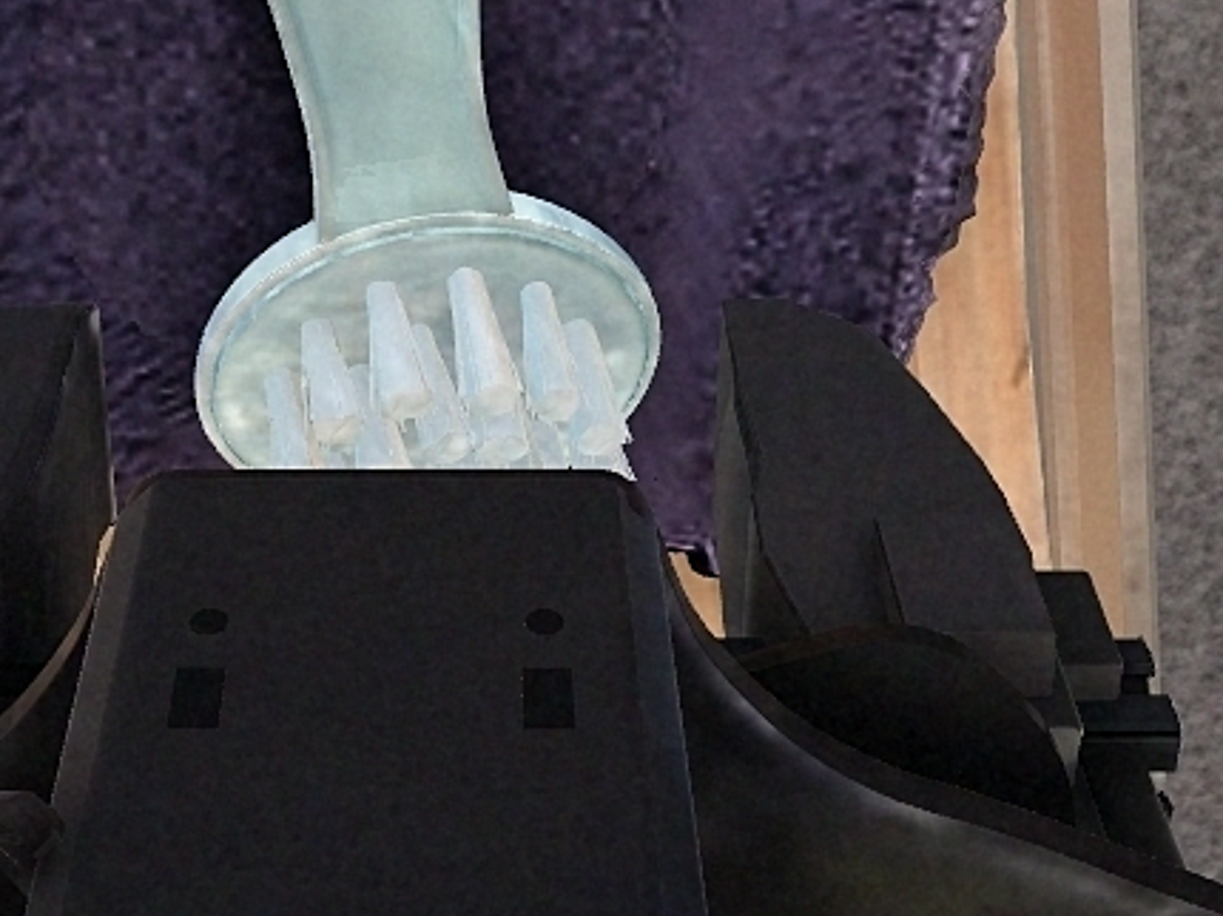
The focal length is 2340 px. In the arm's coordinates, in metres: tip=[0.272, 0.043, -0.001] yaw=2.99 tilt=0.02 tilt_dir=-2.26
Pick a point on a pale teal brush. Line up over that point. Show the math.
Pale teal brush: pixel (533, 300)
Going straight down, the gripper lands at: (410, 371)
Offset right in the image ≈ 0.011 m
Offset up in the image ≈ 0.006 m
Image right, in the arm's axes = (cos(yaw), sin(yaw)) = (cos(2.99), sin(2.99)) = (-0.989, 0.151)
Image up, in the arm's axes = (-sin(yaw), cos(yaw)) = (-0.151, -0.989)
Move = offset right × image right + offset up × image up = 0.011 × (-0.989, 0.151) + 0.006 × (-0.151, -0.989) = (-0.012, -0.004) m
Goal = tip + move = (0.272, 0.043) + (-0.012, -0.004) = (0.260, 0.039) m
Distance to move = √((-0.012)² + (-0.004)²) = 0.013 m
Lined up before moving (within 0.02 m)? 0.013 < 0.02, so yes
